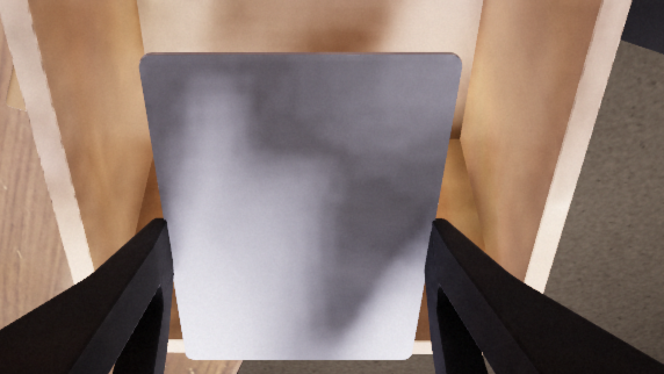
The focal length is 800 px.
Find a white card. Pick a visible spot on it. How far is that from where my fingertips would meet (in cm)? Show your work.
Where the fingertips would meet: at (299, 242), depth: about 16.7 cm
White card: at (339, 186), depth: about 15.3 cm
Ahead = object depth - fingertip depth = 15.3 - 16.7 = -1.4 cm
Right of the fingertips: about 0.8 cm
Down from the fingertips: about -1.1 cm
Total distance = sqrt(ahead^2 + right^2 + down^2) = sqrt((-1.4)^2 + 0.8^2 + (-1.1)^2) = 2.0 cm
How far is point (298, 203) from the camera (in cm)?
15.6
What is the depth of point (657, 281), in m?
1.773
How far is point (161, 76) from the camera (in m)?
0.135
